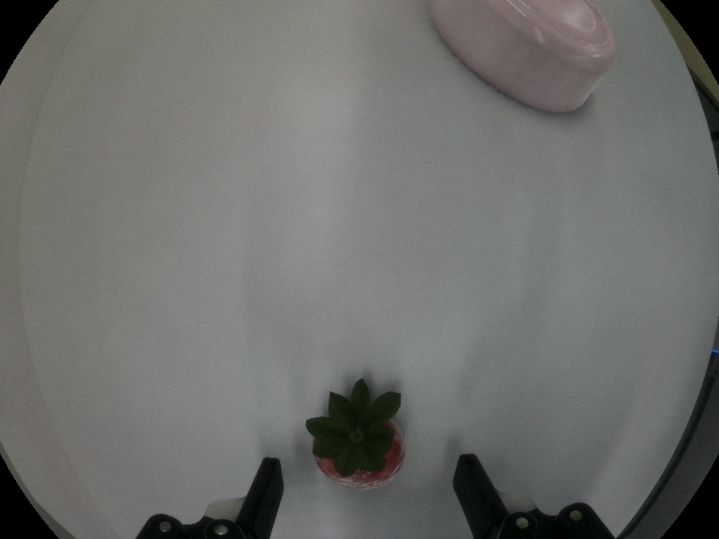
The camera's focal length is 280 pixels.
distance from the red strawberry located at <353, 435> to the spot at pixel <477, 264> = 4 inches
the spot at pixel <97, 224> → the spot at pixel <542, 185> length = 10 inches
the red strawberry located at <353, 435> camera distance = 4 inches
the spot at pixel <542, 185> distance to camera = 5 inches
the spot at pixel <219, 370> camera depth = 5 inches
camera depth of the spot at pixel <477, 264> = 5 inches
